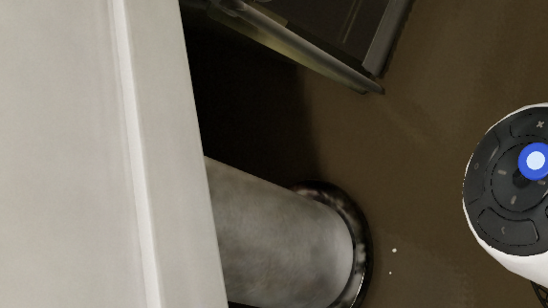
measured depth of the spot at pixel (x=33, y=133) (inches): 15.2
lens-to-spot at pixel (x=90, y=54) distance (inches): 17.7
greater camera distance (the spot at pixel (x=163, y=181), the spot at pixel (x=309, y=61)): spot at pixel (x=309, y=61)
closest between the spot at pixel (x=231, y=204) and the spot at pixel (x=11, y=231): spot at pixel (x=11, y=231)
